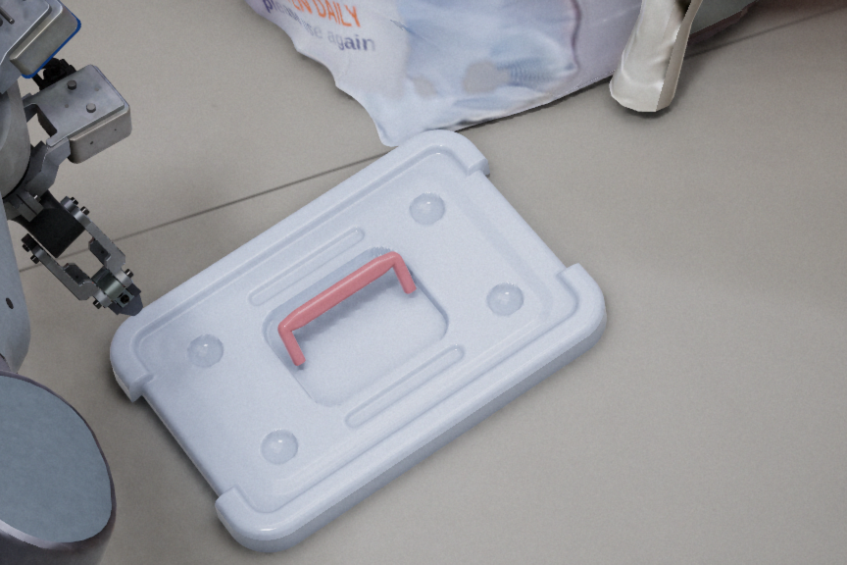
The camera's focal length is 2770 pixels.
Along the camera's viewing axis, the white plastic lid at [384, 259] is 5.8 ft out.
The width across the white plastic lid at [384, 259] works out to 0.9 ft.
